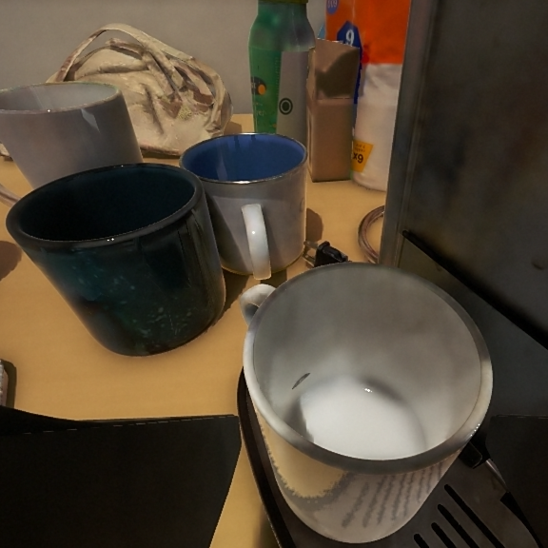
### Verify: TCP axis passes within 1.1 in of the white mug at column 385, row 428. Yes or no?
no

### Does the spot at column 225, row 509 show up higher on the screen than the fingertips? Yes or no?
No.

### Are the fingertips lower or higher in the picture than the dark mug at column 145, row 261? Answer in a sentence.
The fingertips are lower in the picture.

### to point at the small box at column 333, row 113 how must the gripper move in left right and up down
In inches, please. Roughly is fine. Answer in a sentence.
Pointing the fingers straight at the small box calls for a shift of 0 in to the left and 5 in up.

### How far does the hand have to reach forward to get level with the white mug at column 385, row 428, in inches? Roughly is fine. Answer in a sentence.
For the fingertips to be even with the white mug at column 385, row 428, the arm must advance 2 in.

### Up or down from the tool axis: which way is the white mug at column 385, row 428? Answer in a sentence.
To aim directly at the white mug at column 385, row 428, the end effector must shift, in its own frame, down.

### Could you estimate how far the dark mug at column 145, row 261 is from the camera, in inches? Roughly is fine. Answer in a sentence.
The scene depth at the dark mug at column 145, row 261 is 7 in.

